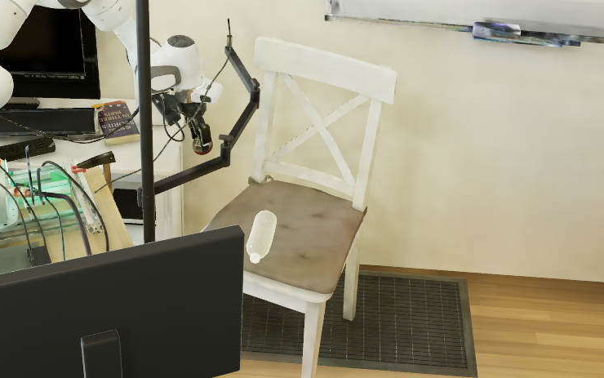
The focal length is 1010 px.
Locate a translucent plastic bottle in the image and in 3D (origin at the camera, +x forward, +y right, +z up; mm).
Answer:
[256,242], at (2735, -122, -143)

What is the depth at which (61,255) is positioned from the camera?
2341mm

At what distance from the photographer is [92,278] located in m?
1.569

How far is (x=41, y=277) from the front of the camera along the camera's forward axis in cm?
153.0

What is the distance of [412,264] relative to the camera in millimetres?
3524

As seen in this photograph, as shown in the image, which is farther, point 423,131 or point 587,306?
point 587,306

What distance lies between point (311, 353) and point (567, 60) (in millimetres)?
1156

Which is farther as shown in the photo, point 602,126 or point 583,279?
point 583,279

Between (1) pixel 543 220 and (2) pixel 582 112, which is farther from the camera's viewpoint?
(1) pixel 543 220

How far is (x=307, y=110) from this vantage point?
2.959m

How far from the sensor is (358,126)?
3.197m

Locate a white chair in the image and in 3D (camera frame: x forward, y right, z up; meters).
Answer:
(378, 78), at (2.800, 0.211, 0.305)

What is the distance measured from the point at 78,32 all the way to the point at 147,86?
0.915 meters

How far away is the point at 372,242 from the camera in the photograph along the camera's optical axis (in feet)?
11.404

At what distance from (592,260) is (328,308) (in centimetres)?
92.7

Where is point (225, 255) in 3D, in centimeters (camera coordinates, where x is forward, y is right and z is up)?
(165.3, -12.5, -10.9)

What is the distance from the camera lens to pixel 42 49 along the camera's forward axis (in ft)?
9.655

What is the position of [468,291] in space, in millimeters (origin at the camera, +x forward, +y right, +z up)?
(3451, 569, -351)

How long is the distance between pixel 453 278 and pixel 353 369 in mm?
566
